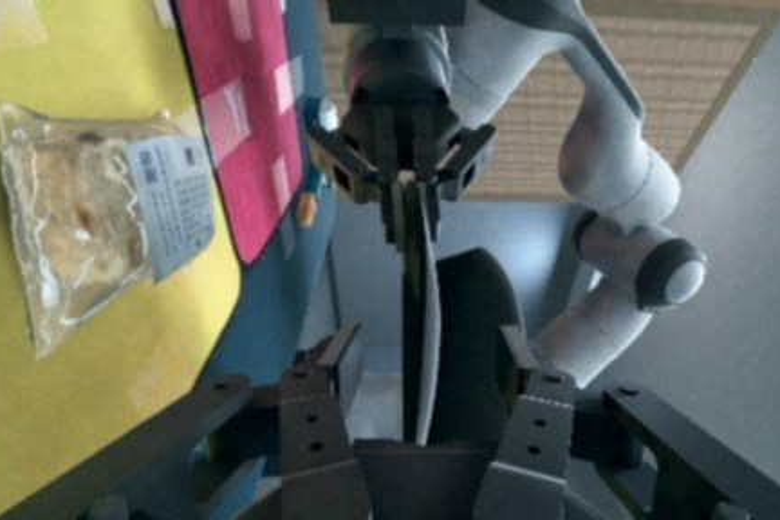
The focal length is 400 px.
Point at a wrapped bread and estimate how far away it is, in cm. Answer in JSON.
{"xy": [150, 217], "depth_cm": 18.7}
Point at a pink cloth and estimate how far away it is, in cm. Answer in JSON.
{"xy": [230, 78], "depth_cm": 37.4}
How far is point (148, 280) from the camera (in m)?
0.255
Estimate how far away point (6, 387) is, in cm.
16.4
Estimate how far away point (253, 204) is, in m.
0.432
